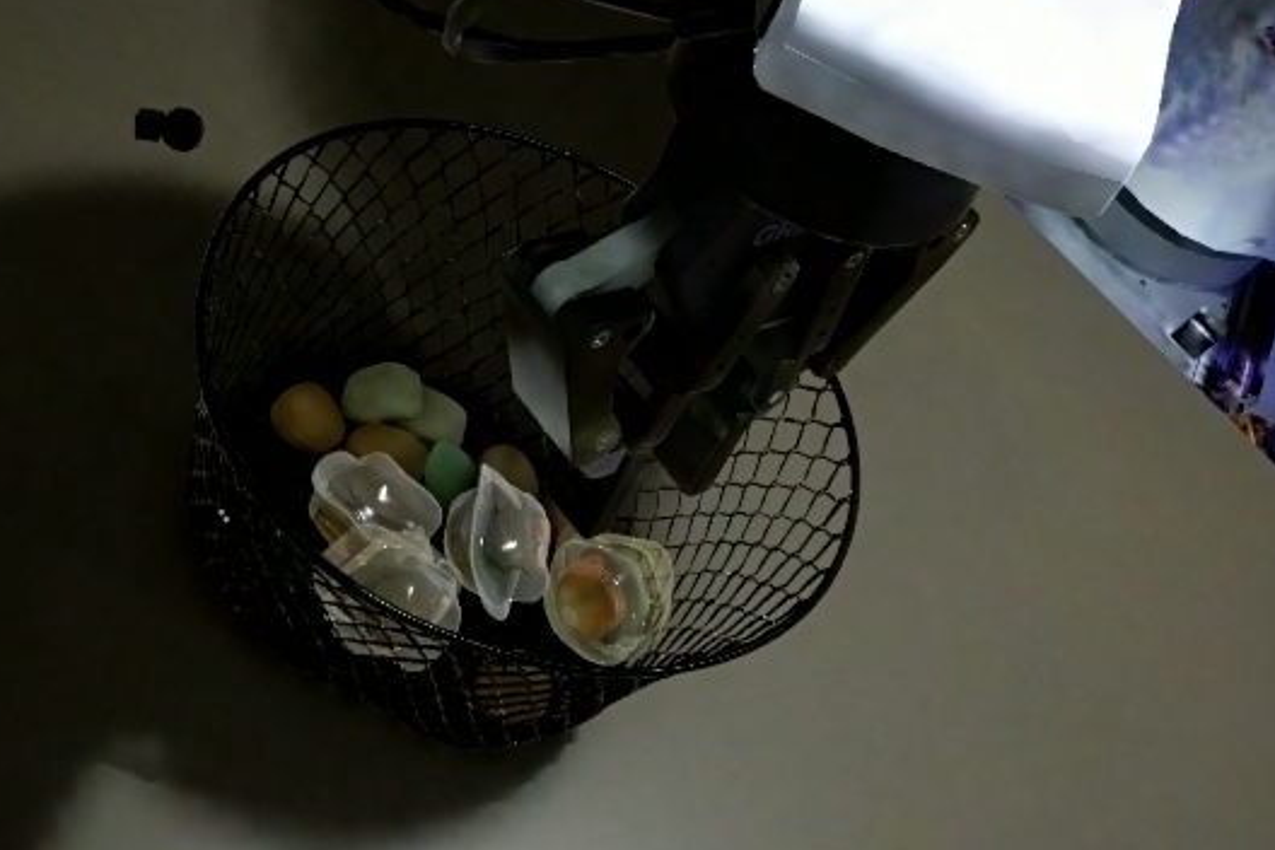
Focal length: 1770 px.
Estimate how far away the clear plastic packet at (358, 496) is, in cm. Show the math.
Real size ≈ 3.7 cm
Edges: (311, 499), (429, 493)
Size in pixels = √((429 - 311)² + (499 - 493)²) = 118 px
Depth = focal length × real size / size in pixels = 1770 × 3.7 / 118 = 55.5 cm
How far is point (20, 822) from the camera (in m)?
0.49
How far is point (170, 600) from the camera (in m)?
0.54
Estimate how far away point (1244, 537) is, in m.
0.75
